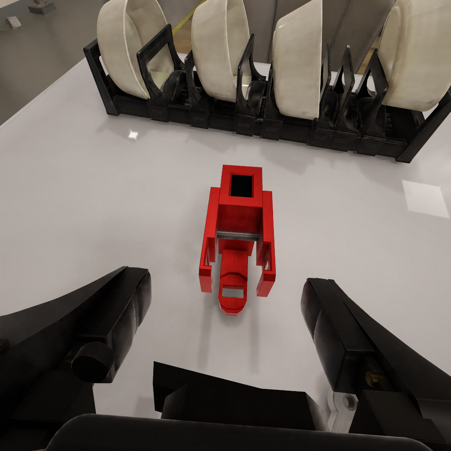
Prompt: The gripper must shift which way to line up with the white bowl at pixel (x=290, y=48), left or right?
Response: Right

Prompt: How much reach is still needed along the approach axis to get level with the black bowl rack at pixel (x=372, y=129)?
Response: Around 192 mm

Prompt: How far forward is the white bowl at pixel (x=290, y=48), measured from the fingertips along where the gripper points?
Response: Around 174 mm

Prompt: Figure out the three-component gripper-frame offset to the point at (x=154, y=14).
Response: Left 93 mm, up 220 mm, forward 278 mm

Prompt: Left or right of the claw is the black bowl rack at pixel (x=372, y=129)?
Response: Right

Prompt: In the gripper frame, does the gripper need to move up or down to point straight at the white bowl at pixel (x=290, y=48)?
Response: Up

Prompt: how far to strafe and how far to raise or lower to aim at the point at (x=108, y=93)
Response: Left 149 mm, up 125 mm

